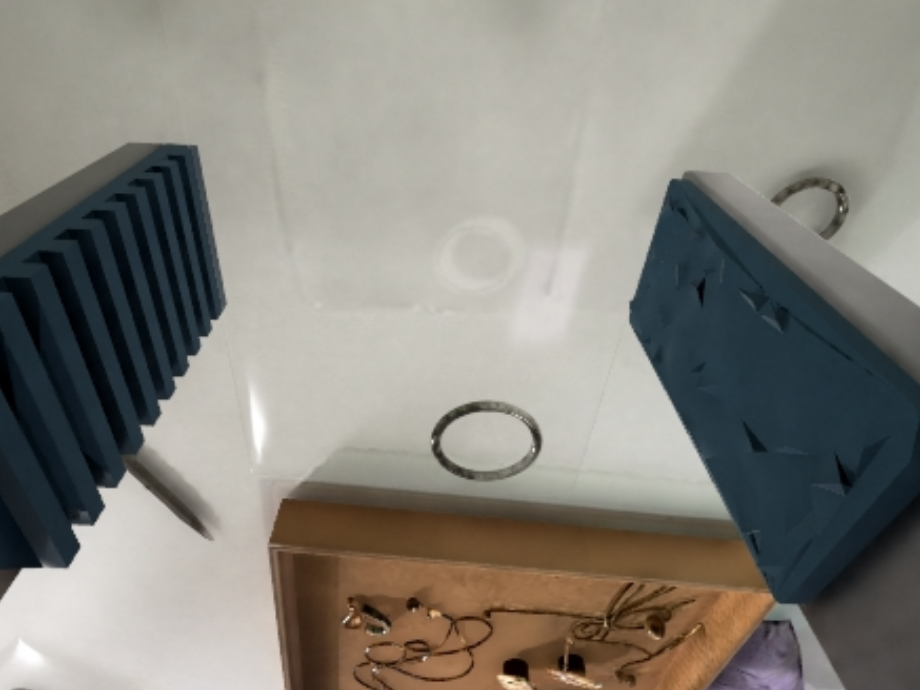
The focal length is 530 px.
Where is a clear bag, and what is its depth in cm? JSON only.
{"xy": [476, 276], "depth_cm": 7.0}
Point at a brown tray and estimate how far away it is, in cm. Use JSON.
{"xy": [342, 550], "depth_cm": 16.4}
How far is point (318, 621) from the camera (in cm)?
21.5
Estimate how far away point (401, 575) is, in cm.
19.5
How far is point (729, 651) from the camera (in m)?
0.19
